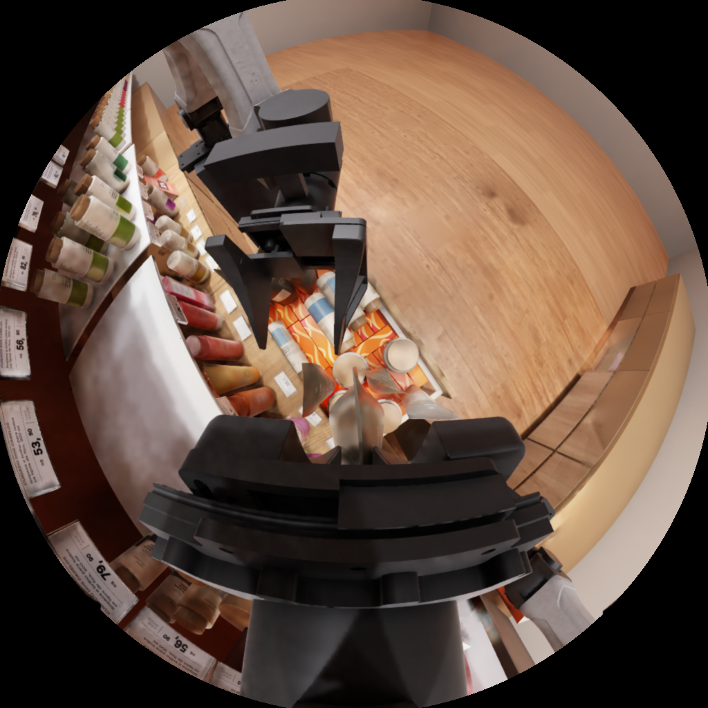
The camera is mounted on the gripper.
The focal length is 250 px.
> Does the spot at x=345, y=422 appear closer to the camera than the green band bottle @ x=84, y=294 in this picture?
yes
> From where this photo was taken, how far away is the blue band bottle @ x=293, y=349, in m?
about 0.608 m
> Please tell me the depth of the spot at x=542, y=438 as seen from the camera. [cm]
about 95.8 cm
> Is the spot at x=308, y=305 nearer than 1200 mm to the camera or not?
yes
